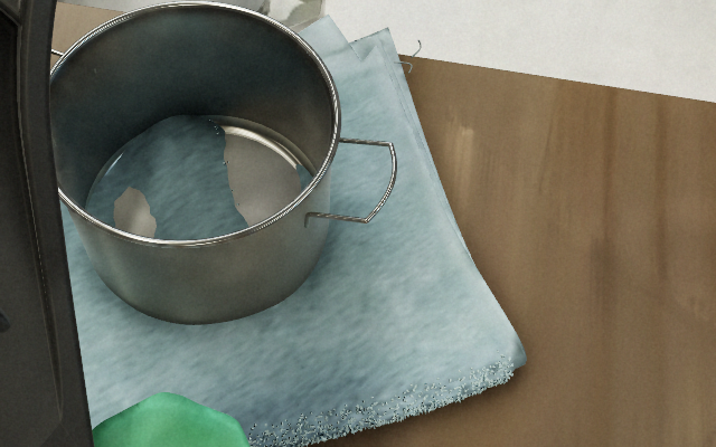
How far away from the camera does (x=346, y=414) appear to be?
300 mm

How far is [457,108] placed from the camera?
1.248 feet

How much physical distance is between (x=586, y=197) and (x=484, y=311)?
3.26 inches

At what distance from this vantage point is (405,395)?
30.4 cm

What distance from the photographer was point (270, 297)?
0.30 meters

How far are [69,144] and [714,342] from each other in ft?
0.84

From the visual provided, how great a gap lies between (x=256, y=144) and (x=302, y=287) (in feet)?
0.22

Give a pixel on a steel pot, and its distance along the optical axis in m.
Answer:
(189, 283), 0.272 m

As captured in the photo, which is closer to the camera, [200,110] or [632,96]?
[200,110]

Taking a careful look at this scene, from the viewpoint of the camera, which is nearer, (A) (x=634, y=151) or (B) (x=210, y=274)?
(B) (x=210, y=274)

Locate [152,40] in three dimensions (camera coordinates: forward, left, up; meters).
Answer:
(0.300, 0.072, 0.064)

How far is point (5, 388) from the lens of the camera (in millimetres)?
136

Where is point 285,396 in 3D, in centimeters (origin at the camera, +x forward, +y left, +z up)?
(29.6, 2.5, -6.0)

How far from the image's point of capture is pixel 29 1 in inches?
4.42

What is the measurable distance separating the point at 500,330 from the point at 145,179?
0.15m

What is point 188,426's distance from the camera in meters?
0.17

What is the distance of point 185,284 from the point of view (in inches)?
10.74

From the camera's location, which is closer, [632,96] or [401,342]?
[401,342]
